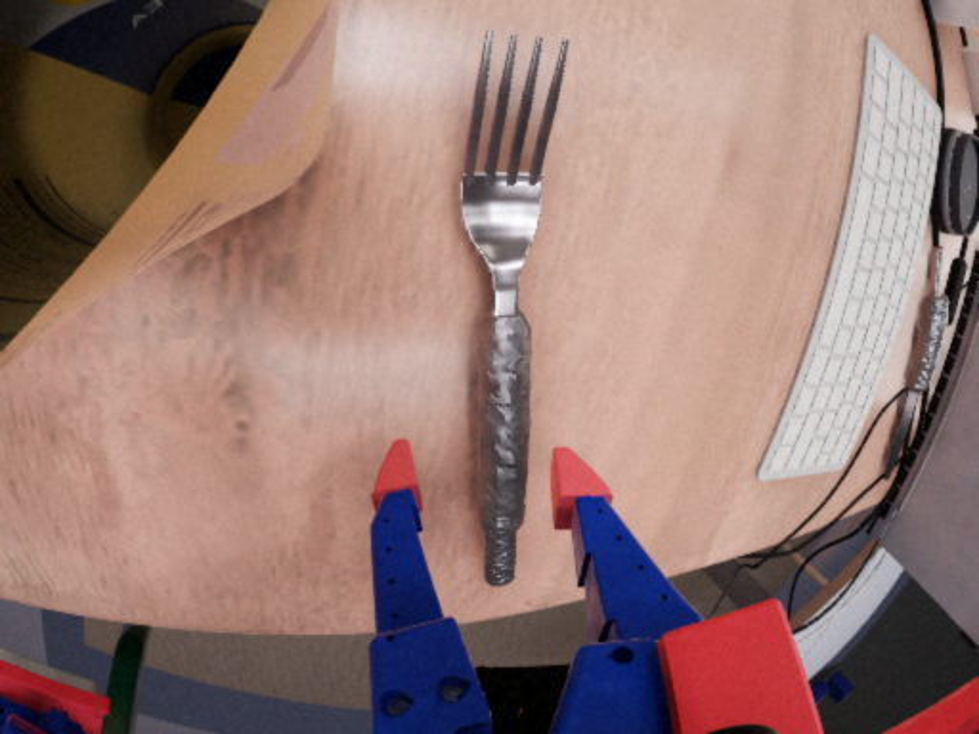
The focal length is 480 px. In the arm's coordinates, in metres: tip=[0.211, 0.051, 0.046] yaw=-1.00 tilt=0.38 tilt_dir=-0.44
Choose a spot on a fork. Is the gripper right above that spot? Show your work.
Fork: at (492, 194)
Where the gripper would land: (483, 426)
Error right in the picture: about 0.006 m
Error up in the picture: about 0.076 m
Picture right, in the arm's axes = (cos(yaw), sin(yaw)) = (cos(-1.00), sin(-1.00)) = (0.540, -0.841)
Picture up, in the arm's axes = (-sin(yaw), cos(yaw)) = (0.841, 0.540)
Move = error right * picture right + error up * picture up = 0.006 * (0.540, -0.841) + 0.076 * (0.841, 0.540) = (0.067, 0.036) m
Goal = tip + move = (0.211, 0.051) + (0.067, 0.036) = (0.278, 0.087) m
Length of the move = sqrt(0.067^2 + 0.036^2) = 0.076 m
Lined up (within 0.02 m)? 0.076 >= 0.02, so no
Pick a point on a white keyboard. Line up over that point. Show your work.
White keyboard: at (867, 281)
Where the gripper would land: (483, 426)
Error right in the picture: about 0.241 m
Error up in the picture: about 0.042 m
Picture right, in the arm's axes = (cos(yaw), sin(yaw)) = (cos(-1.00), sin(-1.00)) = (0.540, -0.841)
Picture up, in the arm's axes = (-sin(yaw), cos(yaw)) = (0.841, 0.540)
Move = error right * picture right + error up * picture up = 0.241 * (0.540, -0.841) + 0.042 * (0.841, 0.540) = (0.165, -0.180) m
Goal = tip + move = (0.211, 0.051) + (0.165, -0.180) = (0.376, -0.129) m
Length of the move = sqrt(0.165^2 + (-0.180)^2) = 0.244 m
Lined up before the move (within 0.02 m)? 0.244 >= 0.02, so no
